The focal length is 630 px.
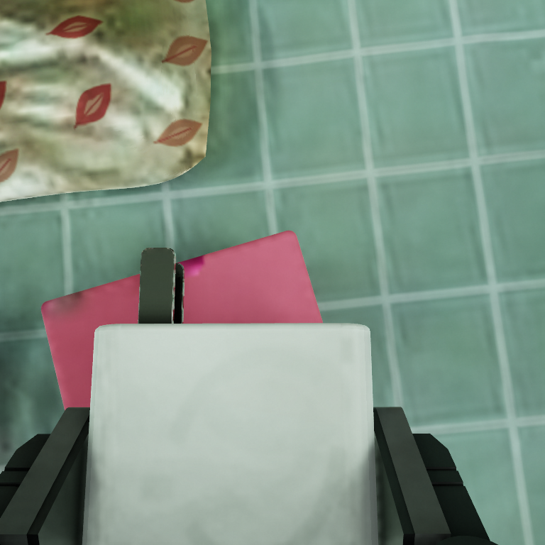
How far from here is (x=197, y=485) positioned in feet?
0.344

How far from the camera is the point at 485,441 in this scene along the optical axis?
22.5 centimetres

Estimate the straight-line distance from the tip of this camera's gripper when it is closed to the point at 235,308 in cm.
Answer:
4.9

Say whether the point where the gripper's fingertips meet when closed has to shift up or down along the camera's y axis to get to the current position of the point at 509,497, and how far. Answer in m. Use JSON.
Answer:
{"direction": "down", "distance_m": 0.043}

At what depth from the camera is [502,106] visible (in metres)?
0.241

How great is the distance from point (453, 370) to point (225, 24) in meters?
0.160

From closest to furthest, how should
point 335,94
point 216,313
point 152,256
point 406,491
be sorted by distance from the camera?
point 406,491, point 152,256, point 216,313, point 335,94

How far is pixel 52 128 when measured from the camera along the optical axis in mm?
217

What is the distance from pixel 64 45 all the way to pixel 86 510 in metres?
0.163

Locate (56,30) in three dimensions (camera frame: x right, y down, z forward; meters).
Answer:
(-0.074, -0.082, 0.215)

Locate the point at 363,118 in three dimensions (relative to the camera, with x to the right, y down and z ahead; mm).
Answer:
(35, -59, 243)

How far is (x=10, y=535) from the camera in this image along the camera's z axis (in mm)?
88

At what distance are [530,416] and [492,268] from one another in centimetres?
5.5

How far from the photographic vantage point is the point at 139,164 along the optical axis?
223mm

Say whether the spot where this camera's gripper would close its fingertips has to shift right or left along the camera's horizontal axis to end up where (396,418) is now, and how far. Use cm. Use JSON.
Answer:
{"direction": "right", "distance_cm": 3.0}

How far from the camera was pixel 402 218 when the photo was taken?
237 millimetres

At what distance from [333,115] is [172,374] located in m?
0.161

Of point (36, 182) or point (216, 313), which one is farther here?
point (36, 182)

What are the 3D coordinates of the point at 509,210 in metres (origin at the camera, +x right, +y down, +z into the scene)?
(0.089, -0.023, 0.235)

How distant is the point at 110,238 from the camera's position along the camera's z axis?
24.0cm

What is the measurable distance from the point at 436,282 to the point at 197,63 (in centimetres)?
12.0

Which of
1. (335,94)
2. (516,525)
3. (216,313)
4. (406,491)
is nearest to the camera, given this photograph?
(406,491)

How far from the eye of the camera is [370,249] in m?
0.236

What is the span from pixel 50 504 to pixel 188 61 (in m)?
0.176

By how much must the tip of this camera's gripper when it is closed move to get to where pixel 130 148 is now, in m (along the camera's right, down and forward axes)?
(-0.043, -0.079, 0.098)

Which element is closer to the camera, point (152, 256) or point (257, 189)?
point (152, 256)
